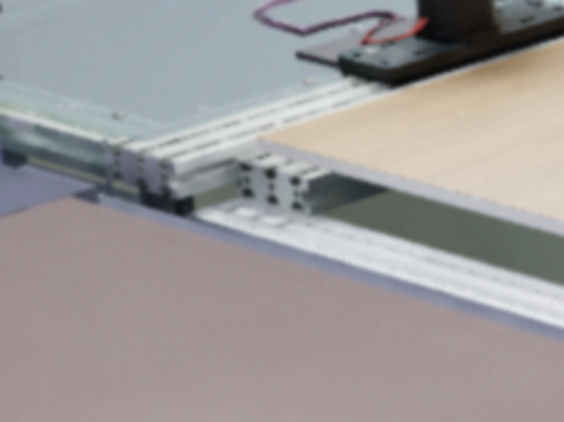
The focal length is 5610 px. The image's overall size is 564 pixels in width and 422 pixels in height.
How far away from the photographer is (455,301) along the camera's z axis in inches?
152.28

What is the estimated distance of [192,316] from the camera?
384.2 cm

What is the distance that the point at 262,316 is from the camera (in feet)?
12.559

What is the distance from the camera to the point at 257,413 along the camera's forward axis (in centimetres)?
363.7

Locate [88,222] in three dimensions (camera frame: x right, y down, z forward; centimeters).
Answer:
(-14.1, 0.8, 407.5)

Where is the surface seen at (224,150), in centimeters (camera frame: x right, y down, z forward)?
(-4.3, -4.6, 423.5)

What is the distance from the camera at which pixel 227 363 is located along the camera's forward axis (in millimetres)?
3739

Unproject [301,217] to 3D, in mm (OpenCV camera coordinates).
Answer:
(15, 5, 4186)

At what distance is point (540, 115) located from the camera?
4.233 m

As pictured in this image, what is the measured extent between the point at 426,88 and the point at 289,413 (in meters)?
0.746

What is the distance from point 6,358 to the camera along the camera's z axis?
379.3cm

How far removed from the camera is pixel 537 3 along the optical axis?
14.643 ft

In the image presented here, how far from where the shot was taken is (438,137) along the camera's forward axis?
420.2 centimetres
